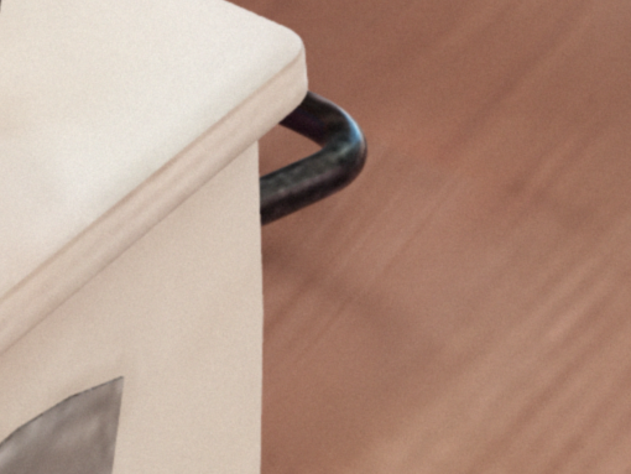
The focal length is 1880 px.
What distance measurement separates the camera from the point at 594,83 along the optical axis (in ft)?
1.334

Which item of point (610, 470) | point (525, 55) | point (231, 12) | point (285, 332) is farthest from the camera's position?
point (525, 55)

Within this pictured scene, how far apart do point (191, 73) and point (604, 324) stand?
5.20 inches

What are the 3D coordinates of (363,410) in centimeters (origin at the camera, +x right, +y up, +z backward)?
(0.8, -3.1, -33.6)

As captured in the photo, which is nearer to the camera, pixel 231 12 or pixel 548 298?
pixel 231 12

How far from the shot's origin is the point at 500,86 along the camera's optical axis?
15.97 inches

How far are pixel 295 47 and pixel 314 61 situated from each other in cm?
16.1

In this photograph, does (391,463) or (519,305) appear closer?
(391,463)

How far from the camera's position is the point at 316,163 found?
0.324 m

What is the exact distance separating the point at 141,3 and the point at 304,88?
0.085 feet

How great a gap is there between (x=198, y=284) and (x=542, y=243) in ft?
0.392

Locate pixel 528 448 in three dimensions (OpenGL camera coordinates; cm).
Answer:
(3.7, -3.7, -32.9)

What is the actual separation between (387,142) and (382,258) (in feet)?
0.115

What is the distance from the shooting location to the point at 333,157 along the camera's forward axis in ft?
1.070

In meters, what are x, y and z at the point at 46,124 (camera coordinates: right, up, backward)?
(-0.034, 0.014, -0.238)

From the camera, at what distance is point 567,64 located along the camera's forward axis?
41.1 centimetres

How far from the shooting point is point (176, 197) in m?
0.237

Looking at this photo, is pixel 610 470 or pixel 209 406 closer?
pixel 209 406

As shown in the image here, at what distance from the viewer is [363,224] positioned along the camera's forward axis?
0.372 metres

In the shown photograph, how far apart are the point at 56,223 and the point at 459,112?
7.34 inches

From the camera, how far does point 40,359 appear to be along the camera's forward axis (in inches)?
9.43

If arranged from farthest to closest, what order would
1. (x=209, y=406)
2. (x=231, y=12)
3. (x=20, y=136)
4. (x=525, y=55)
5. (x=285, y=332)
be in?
(x=525, y=55), (x=285, y=332), (x=209, y=406), (x=231, y=12), (x=20, y=136)

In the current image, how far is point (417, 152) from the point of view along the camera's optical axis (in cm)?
38.9
